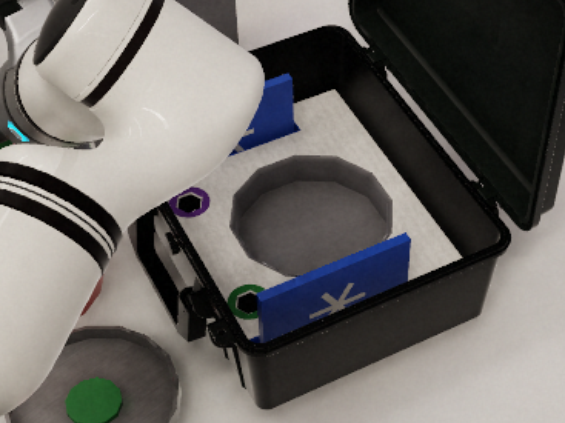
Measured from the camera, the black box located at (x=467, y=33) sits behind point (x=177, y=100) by 423 millimetres.
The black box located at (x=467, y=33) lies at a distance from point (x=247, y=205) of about 233 millimetres.
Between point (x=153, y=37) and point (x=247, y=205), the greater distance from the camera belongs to point (x=247, y=205).
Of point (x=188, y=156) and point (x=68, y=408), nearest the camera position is point (x=188, y=156).
